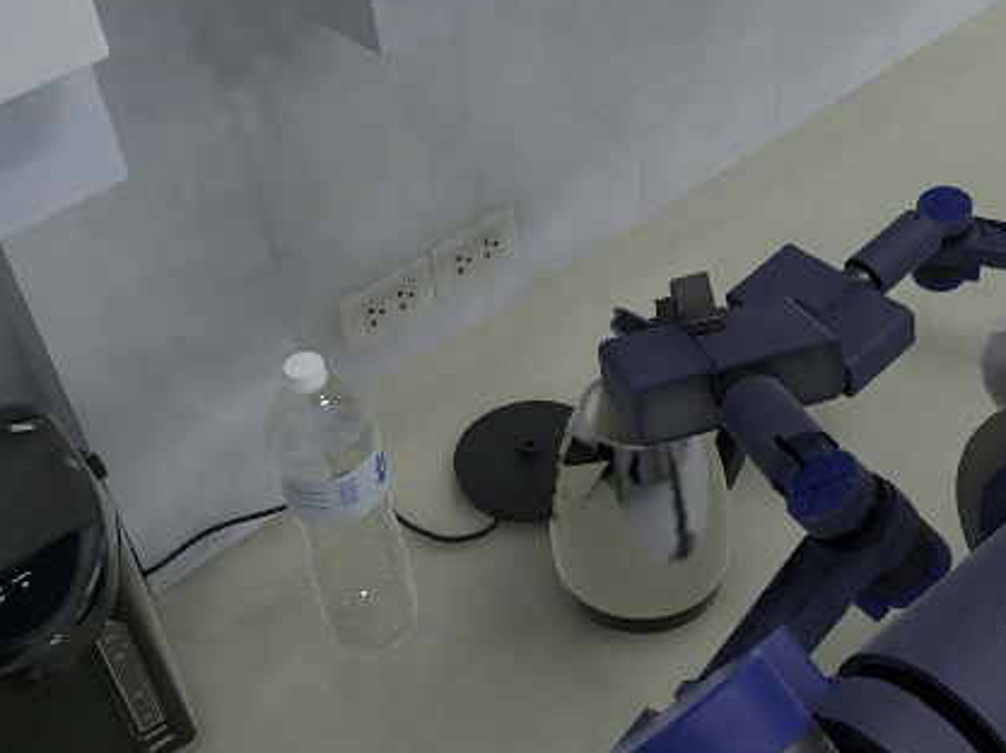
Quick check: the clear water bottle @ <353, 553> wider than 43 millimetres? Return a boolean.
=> true
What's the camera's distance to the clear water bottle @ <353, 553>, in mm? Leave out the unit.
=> 1059
